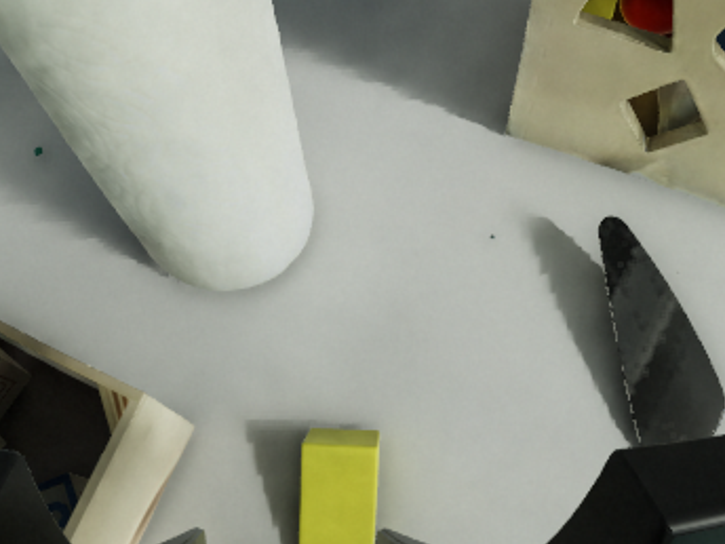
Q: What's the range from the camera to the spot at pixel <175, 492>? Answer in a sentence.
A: From the look of it, the spot at pixel <175, 492> is 25.8 cm from the camera.
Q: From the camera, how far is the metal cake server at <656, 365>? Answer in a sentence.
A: The distance from the camera to the metal cake server at <656, 365> is 26.0 cm.
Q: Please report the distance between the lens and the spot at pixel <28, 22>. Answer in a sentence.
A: Along the camera's viewing axis, the spot at pixel <28, 22> is 13.9 cm out.
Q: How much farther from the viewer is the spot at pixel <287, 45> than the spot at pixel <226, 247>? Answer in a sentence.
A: Depth-wise, the spot at pixel <287, 45> exceeds the spot at pixel <226, 247> by 10.1 cm.
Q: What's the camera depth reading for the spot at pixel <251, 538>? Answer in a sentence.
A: Measured from the camera, the spot at pixel <251, 538> is 24.9 cm away.
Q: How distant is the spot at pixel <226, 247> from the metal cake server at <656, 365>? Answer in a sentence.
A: The actual distance between the metal cake server at <656, 365> and the spot at pixel <226, 247> is close to 18.8 cm.
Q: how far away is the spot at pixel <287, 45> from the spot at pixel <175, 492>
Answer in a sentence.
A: From the spot at pixel <175, 492> to the spot at pixel <287, 45> it is 24.8 cm.
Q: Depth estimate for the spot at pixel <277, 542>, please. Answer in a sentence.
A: The spot at pixel <277, 542> has a depth from the camera of 24.8 cm.
